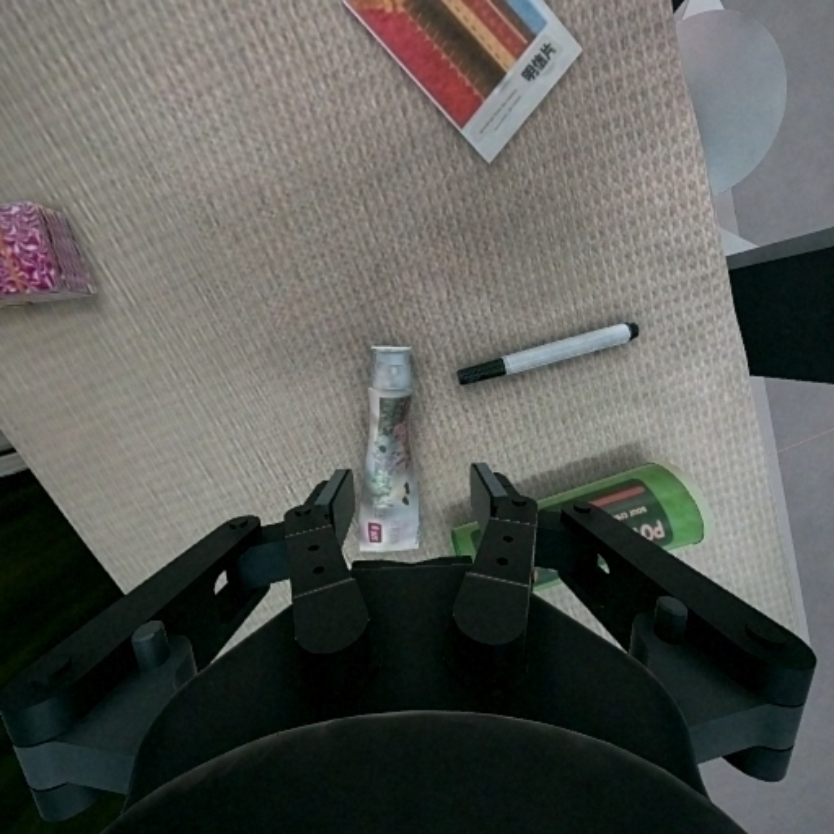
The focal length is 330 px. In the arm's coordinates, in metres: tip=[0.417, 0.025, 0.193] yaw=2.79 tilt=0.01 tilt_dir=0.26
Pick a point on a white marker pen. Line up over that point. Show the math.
White marker pen: pixel (525, 362)
Spot straight below the gripper: (412, 418)
Error right in the image ≈ 0.091 m
Error up in the image ≈ 0.046 m
Image right, in the arm's axes = (cos(yaw), sin(yaw)) = (cos(2.79), sin(2.79)) = (-0.939, 0.344)
Image up, in the arm's axes = (-sin(yaw), cos(yaw)) = (-0.344, -0.939)
Move = error right × image right + error up × image up = 0.091 × (-0.939, 0.344) + 0.046 × (-0.344, -0.939) = (-0.101, -0.012) m
New position = tip + move = (0.417, 0.025) + (-0.101, -0.012) = (0.316, 0.013) m
Distance to move = √((-0.101)² + (-0.012)²) = 0.102 m
Lined up before the move (within 0.02 m)? 0.102 ≥ 0.02, so no
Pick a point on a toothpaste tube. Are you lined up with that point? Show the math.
Toothpaste tube: pixel (393, 378)
Spot straight below the gripper: (412, 418)
Error right in the image ≈ -0.013 m
Error up in the image ≈ 0.040 m
Image right, in the arm's axes = (cos(yaw), sin(yaw)) = (cos(2.79), sin(2.79)) = (-0.939, 0.344)
Image up, in the arm's axes = (-sin(yaw), cos(yaw)) = (-0.344, -0.939)
Move = error right × image right + error up × image up = -0.013 × (-0.939, 0.344) + 0.040 × (-0.344, -0.939) = (-0.002, -0.042) m
New position = tip + move = (0.417, 0.025) + (-0.002, -0.042) = (0.415, -0.017) m
Distance to move = √((-0.002)² + (-0.042)²) = 0.042 m
Lined up (within 0.02 m)? 0.042 ≥ 0.02, so no
